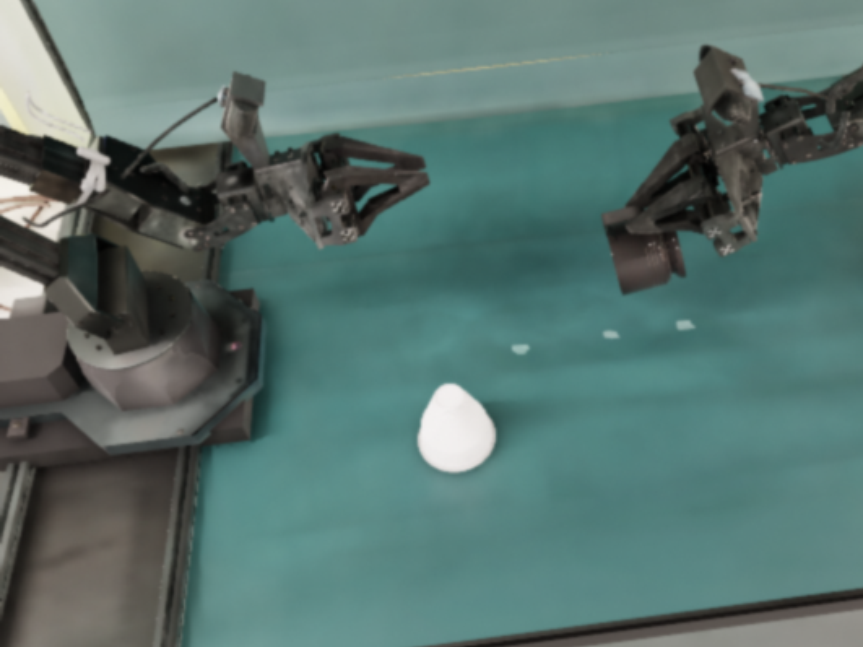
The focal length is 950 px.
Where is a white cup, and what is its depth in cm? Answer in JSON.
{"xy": [447, 428], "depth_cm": 92.1}
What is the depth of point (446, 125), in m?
1.288
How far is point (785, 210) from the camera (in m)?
1.160
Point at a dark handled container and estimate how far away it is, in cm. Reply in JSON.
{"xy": [639, 257], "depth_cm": 92.1}
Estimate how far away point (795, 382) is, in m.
1.004
